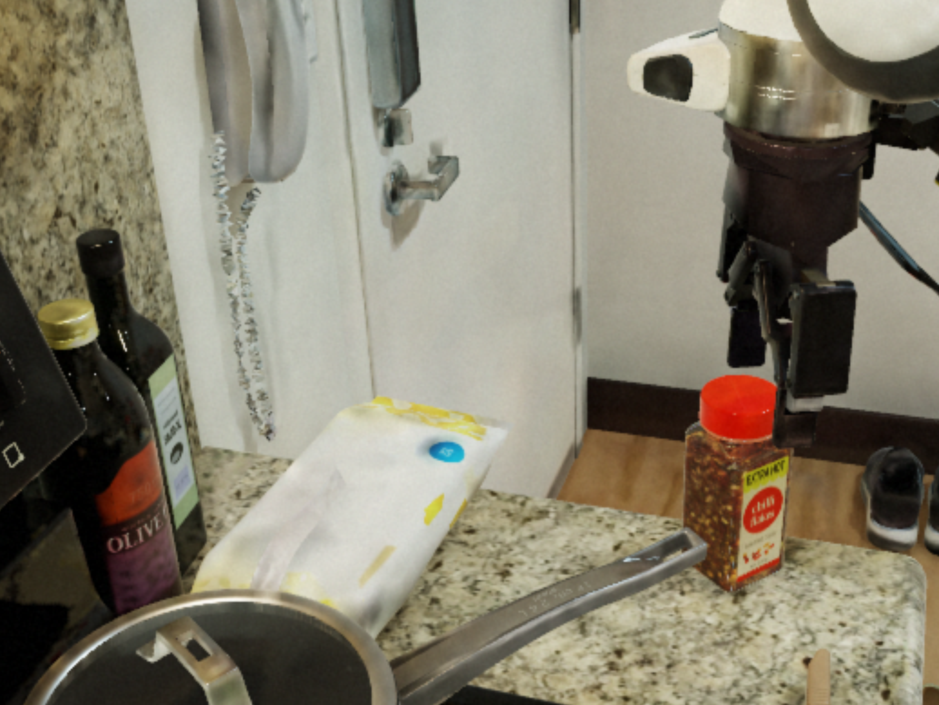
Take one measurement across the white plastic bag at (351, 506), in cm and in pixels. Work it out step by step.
Physical size ≈ 13.4 cm
Endpoints: (290, 467), (431, 559)
Apparent size = sqrt((431 - 290)^2 + (559 - 467)^2) = 168 px
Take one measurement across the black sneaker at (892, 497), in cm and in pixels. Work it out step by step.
Physical size ≈ 18.4 cm
Endpoints: (892, 447), (892, 550)
Apparent size = 550 - 447 = 103 px
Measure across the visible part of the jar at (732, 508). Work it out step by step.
Physical size ≈ 7.4 cm
Endpoints: (683, 504), (788, 513)
Apparent size = sqrt((788 - 683)^2 + (513 - 504)^2) = 105 px
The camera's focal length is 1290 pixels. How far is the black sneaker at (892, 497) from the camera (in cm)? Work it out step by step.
Distance = focal length * physical size / apparent size = 1290 * 18.4 / 103 = 230.4 cm
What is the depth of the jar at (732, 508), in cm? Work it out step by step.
Distance = focal length * physical size / apparent size = 1290 * 7.4 / 105 = 90.9 cm
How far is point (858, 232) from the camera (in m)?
2.354
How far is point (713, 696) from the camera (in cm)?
83.7
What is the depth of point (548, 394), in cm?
234.8
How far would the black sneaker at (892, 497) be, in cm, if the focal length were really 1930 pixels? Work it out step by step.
Distance = focal length * physical size / apparent size = 1930 * 18.4 / 103 = 344.8 cm
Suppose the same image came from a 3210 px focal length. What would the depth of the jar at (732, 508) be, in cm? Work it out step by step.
Distance = focal length * physical size / apparent size = 3210 * 7.4 / 105 = 226.2 cm
